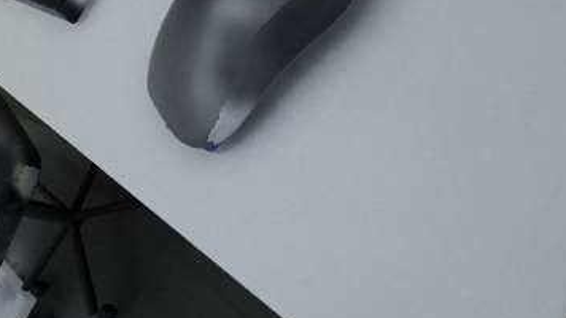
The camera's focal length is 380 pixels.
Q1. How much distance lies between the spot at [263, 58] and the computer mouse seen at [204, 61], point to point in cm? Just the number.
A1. 2.2

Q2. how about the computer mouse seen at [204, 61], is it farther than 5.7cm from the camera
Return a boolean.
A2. true

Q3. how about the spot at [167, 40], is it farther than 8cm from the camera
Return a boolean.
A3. true

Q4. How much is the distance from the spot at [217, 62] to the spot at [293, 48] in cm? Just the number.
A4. 3.0

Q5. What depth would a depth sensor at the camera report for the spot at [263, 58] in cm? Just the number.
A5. 13.7

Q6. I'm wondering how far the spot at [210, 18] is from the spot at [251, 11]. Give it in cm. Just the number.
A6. 1.6

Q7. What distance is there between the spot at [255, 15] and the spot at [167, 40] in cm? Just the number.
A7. 4.2

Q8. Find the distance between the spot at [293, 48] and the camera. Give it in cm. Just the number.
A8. 14.3

